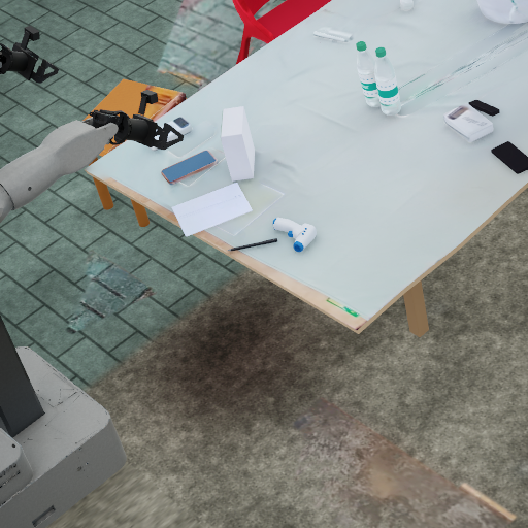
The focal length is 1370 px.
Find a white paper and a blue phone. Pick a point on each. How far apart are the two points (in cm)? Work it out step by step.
White paper: at (212, 206), depth ≈ 409.8 cm
Blue phone: at (197, 164), depth ≈ 425.6 cm
Offset across the image ≈ 14.9 cm
Depth offset = 425.6 − 409.8 = 15.8 cm
Straight-line distance = √(offset across the image² + depth offset²) = √(14.9² + 15.8²) = 21.7 cm
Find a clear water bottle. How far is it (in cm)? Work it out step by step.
Location: (387, 85)
Edge pixels: (377, 87), (396, 83)
Span in pixels = √((396 − 377)² + (87 − 83)²) = 19 px
Actual span ≈ 6.0 cm
Depth = focal length × actual span / span in pixels = 1370 × 6.0 / 19 = 432.6 cm
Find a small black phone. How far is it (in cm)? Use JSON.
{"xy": [508, 158], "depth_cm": 398.6}
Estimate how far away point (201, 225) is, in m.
4.044
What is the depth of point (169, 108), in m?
4.802
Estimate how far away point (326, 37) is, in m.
4.652
